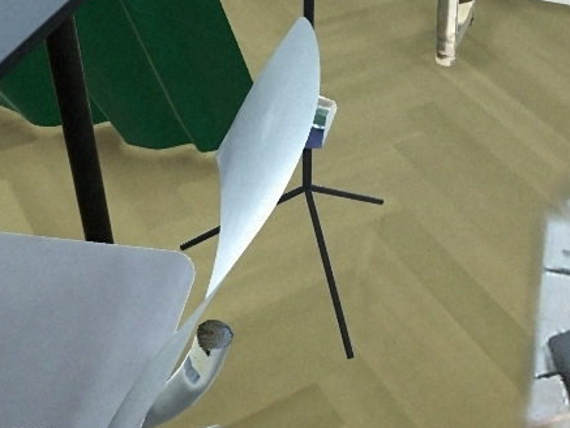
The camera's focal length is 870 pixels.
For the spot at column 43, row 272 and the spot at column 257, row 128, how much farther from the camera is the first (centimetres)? about 18.6cm
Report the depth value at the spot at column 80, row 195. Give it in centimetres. about 127.5cm
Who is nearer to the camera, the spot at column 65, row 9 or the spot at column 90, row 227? the spot at column 65, row 9
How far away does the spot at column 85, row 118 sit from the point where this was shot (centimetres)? about 119.2cm
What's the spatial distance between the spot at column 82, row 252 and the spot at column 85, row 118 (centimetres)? about 17.6cm
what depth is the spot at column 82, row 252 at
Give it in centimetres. about 118.2cm
